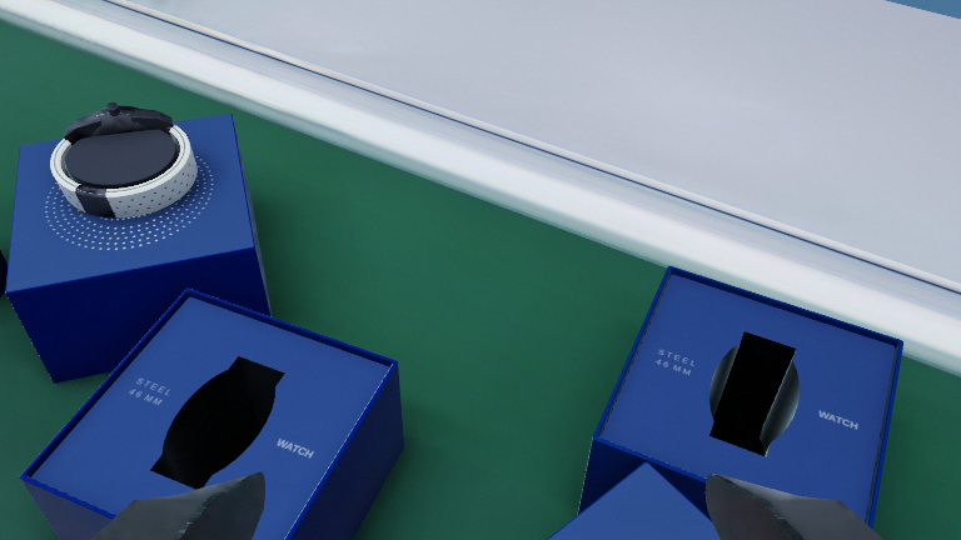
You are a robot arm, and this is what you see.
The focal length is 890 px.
the watch how wide
(Unit: centimeters) Answer: about 7.1 centimeters
Depth of the watch from the viewer, in centimeters? Answer: about 48.5 centimeters
